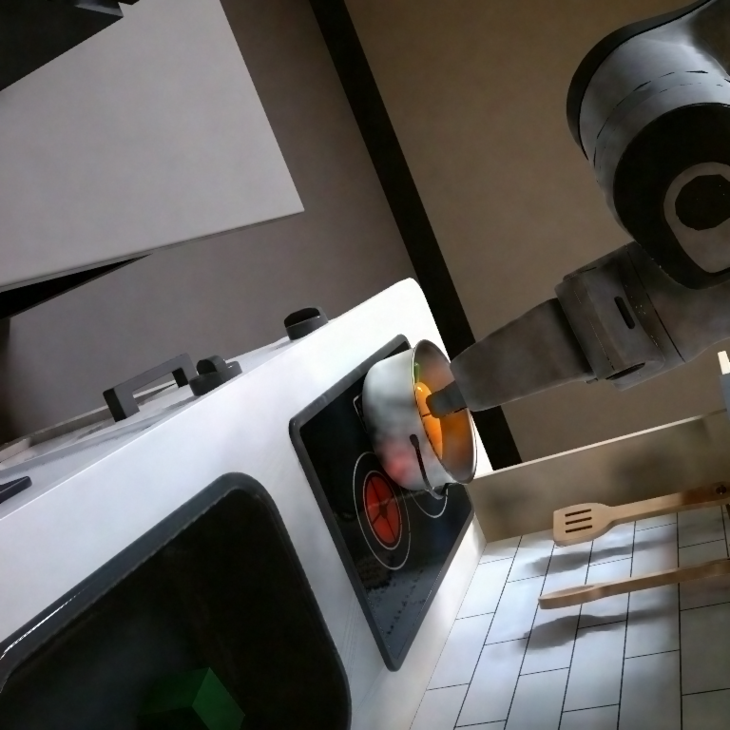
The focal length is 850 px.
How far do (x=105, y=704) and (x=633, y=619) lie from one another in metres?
0.370

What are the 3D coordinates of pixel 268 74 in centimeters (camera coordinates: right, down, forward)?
(-24.4, -73.4, 216.0)

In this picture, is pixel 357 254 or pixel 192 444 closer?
pixel 192 444

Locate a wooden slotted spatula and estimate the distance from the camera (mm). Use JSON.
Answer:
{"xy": [569, 527], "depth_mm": 741}

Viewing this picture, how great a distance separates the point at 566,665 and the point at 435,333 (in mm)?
406

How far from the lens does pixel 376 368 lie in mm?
681

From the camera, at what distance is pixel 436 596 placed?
0.699 m

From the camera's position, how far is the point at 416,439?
2.097ft

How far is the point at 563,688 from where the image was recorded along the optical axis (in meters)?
0.564

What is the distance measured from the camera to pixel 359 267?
2.314 meters

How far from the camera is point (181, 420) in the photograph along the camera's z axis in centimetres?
46.5

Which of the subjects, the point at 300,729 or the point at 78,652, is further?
the point at 300,729

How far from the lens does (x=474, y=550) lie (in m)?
0.811

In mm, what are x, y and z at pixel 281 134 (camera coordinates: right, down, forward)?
(-206, -572, 2120)

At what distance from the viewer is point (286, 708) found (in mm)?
523

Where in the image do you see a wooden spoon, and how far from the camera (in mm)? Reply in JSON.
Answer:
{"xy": [594, 590], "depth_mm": 620}

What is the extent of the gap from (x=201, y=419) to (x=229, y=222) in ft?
1.258

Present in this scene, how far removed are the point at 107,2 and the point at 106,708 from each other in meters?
0.414

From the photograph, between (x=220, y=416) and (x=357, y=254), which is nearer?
(x=220, y=416)
